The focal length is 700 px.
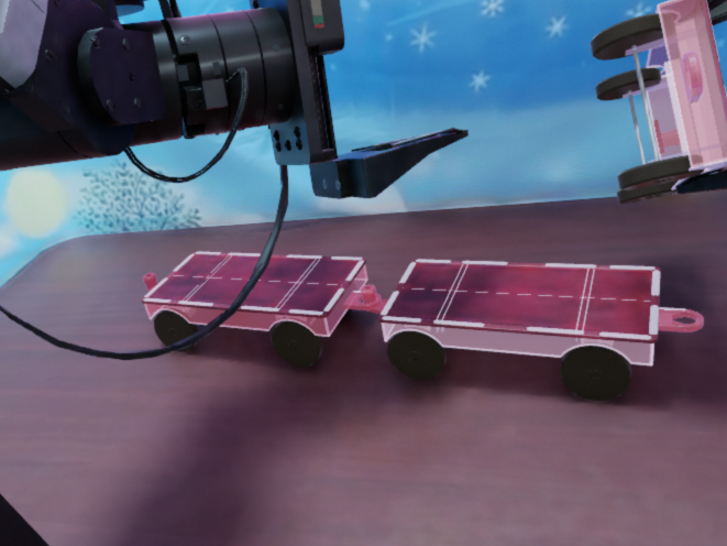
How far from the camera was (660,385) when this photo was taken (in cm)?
40.6

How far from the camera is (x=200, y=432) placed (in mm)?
423

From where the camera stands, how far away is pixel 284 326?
45.4 cm

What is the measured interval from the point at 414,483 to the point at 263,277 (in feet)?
0.635

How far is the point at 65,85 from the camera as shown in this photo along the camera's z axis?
0.752ft

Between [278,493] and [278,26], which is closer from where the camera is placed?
[278,26]

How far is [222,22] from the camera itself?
1.070 feet

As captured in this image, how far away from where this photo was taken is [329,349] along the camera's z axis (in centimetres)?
48.2

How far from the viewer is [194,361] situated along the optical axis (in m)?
0.493

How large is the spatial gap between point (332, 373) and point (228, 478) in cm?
10.4

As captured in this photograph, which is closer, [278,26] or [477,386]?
[278,26]

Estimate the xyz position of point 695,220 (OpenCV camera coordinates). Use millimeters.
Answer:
(252, -39, 564)

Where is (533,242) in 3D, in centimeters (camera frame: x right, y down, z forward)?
(13.4, -2.4, 57.2)

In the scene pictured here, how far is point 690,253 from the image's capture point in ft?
1.715

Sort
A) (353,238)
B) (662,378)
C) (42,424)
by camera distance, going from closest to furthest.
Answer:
(662,378), (42,424), (353,238)

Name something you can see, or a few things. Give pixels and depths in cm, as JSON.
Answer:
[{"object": "red toy carriage", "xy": [673, 42], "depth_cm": 31.6}]

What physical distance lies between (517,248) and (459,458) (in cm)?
23.6

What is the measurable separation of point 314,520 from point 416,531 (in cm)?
5.2
